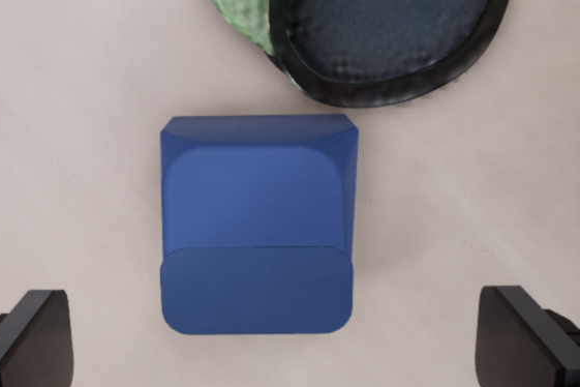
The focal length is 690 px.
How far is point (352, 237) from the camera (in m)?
0.221
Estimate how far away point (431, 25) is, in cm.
24.0
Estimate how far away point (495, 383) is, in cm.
13.3
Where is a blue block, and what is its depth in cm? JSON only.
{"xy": [287, 179], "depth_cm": 20.9}
